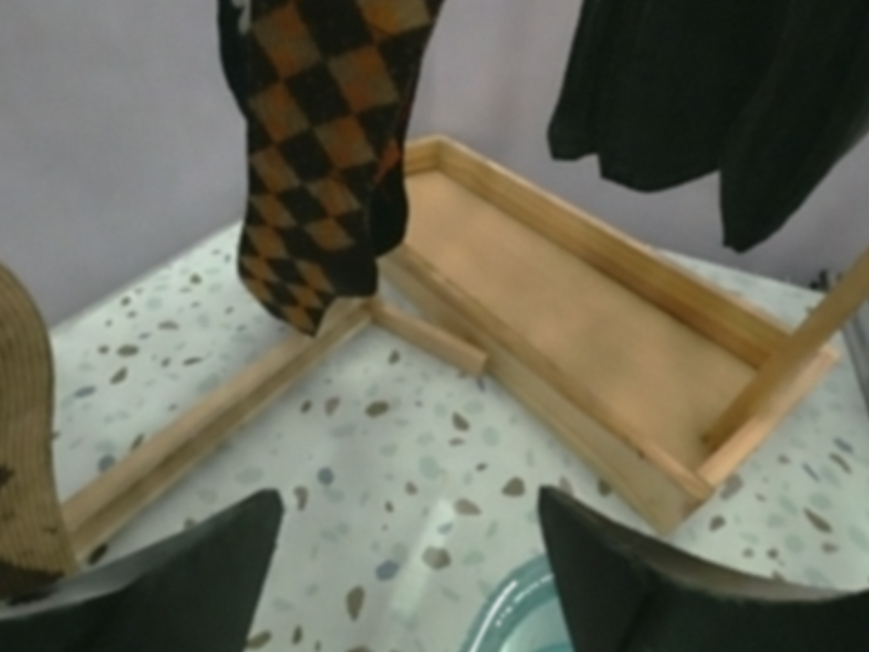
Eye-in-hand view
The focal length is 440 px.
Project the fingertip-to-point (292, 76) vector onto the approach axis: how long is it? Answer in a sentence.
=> The remaining forward travel before the fingers are even with point (292, 76) is 14.0 cm.
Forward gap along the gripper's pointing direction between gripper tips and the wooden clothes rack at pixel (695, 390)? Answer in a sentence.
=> Counting only the direction the gripper points, the wooden clothes rack at pixel (695, 390) is ahead of the jaw tips by 19.9 cm.
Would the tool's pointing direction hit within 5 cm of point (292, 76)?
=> no
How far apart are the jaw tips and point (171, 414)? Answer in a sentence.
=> The straight-line distance between the gripper tips and point (171, 414) is 29.0 cm.
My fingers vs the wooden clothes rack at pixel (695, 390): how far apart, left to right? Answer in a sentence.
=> The left/right gap between the gripper fingers and the wooden clothes rack at pixel (695, 390) measures 25.3 cm to the right.
